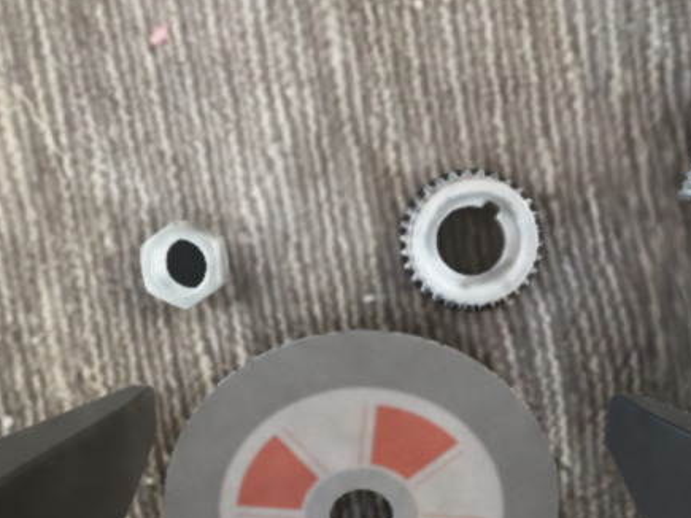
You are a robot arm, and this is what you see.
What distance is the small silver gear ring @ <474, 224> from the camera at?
I'd estimate 13.3 cm.
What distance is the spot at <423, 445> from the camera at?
I'd estimate 13.2 cm.
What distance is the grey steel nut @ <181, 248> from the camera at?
I'd estimate 13.9 cm.
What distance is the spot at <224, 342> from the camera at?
I'd estimate 14.1 cm.
